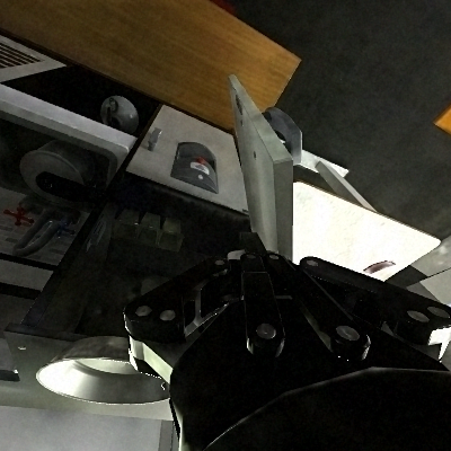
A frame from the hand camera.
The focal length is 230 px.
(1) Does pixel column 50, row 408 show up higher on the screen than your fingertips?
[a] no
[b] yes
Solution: a
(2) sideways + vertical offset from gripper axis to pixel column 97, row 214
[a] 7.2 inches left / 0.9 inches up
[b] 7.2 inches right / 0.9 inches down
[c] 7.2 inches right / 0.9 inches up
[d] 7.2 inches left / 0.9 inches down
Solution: d
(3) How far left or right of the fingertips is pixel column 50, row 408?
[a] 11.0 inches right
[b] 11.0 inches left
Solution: b
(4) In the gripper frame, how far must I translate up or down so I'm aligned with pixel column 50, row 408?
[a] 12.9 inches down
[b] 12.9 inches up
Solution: a
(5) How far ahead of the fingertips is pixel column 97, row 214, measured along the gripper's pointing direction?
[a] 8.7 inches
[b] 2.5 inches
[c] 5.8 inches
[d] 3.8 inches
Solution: c
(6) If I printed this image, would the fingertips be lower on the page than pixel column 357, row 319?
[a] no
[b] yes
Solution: a
